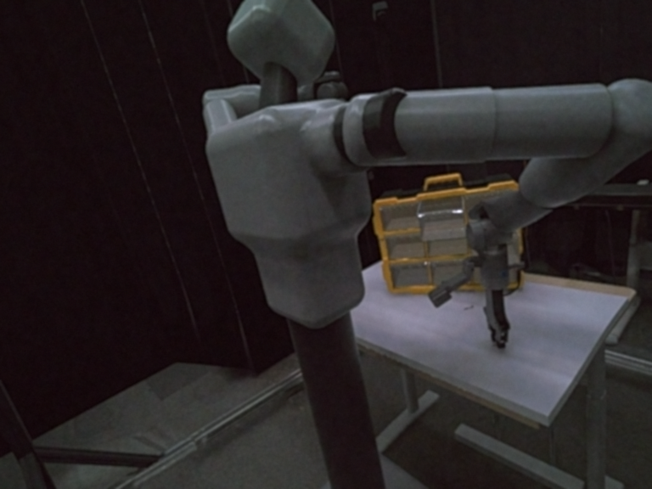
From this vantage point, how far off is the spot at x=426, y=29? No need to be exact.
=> 2.1 m
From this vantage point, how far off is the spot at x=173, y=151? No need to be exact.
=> 2.0 m
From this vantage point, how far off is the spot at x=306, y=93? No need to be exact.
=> 1.0 m
